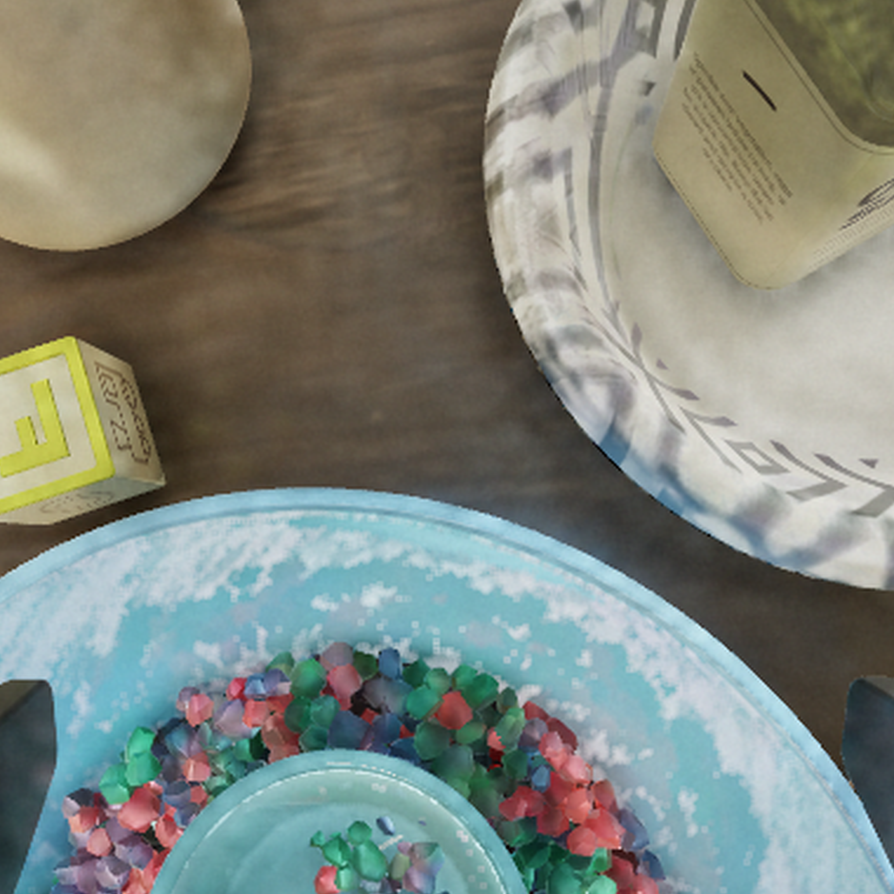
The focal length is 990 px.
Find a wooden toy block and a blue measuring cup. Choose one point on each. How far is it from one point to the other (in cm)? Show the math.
Wooden toy block: pixel (83, 405), depth ≈ 18.7 cm
Blue measuring cup: pixel (224, 885), depth ≈ 17.7 cm
Offset across the image ≈ 9.1 cm
Depth offset = 18.7 − 17.7 = 1.0 cm
Total distance = √(offset across the image² + depth offset²) = √(9.1² + 1.0²) = 9.2 cm
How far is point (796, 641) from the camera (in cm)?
19.9
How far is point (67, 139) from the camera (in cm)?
17.0
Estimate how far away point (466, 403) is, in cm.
21.2
